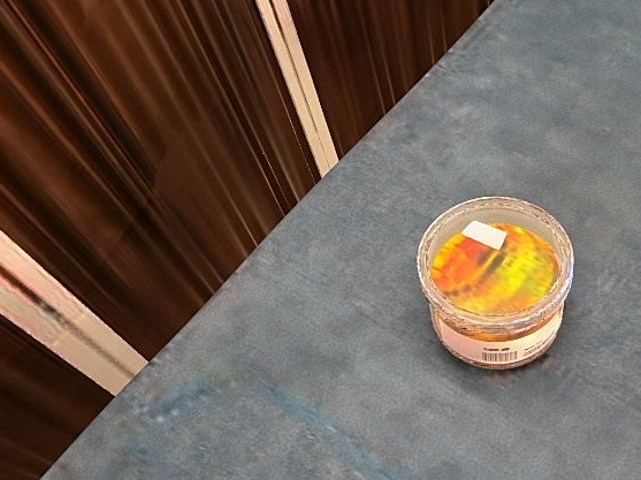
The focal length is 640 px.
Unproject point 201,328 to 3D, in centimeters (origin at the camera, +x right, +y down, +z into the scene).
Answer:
(-8.6, 6.4, 46.1)

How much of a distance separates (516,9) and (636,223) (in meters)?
0.250

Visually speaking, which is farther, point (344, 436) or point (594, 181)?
point (594, 181)

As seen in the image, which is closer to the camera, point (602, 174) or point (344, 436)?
point (344, 436)

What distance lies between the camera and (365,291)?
44.5 centimetres

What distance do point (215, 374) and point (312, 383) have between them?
7.0 cm

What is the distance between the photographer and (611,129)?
473 millimetres

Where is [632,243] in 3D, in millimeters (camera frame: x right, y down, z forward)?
(207, 2, 416)

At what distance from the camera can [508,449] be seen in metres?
0.362

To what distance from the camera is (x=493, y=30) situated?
0.565m

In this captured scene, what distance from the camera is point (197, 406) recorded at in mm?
426

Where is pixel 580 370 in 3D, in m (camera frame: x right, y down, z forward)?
(0.157, 0.078, 0.378)

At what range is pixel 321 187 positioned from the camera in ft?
1.673

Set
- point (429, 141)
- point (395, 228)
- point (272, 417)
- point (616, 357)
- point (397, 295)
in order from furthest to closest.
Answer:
point (429, 141) > point (395, 228) > point (397, 295) > point (272, 417) > point (616, 357)

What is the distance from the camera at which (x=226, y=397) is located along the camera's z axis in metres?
0.425

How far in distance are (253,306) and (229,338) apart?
29mm

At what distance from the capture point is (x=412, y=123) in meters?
0.525

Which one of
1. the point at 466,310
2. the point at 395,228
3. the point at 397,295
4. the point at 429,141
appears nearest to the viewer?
the point at 466,310

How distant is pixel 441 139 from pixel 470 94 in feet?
0.174

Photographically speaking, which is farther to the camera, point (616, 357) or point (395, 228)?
point (395, 228)

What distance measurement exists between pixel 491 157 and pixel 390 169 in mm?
78

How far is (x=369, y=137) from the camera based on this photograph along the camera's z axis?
0.528 m

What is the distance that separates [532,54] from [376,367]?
30.6cm
